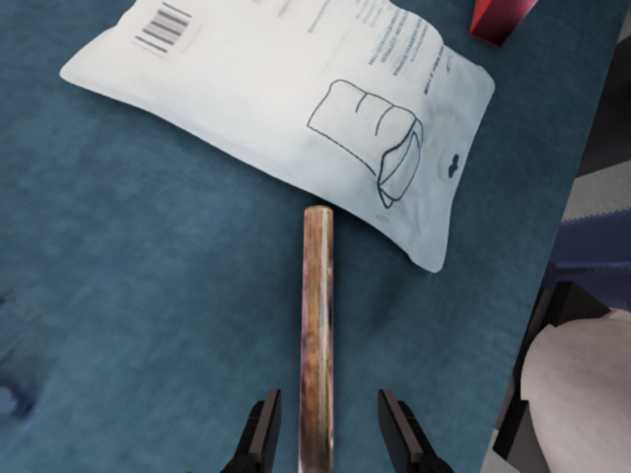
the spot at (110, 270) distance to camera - 15.5cm
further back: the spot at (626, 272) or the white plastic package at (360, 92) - The spot at (626, 272)
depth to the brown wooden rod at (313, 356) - 14.1cm
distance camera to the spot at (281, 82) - 15.3cm
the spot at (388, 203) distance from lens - 17.5cm
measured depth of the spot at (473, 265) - 19.6cm
